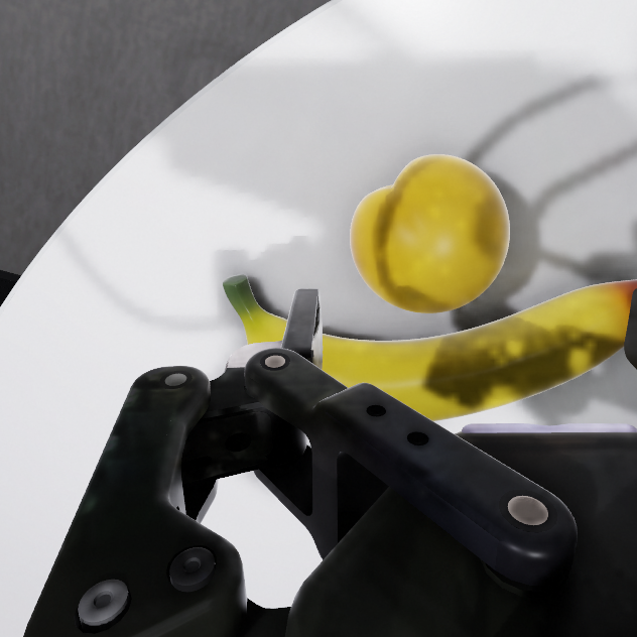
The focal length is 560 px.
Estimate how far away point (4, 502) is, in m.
0.300
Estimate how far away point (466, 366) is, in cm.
23.3
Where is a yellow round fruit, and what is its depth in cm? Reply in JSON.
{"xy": [426, 231], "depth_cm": 19.5}
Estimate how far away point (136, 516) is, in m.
0.075
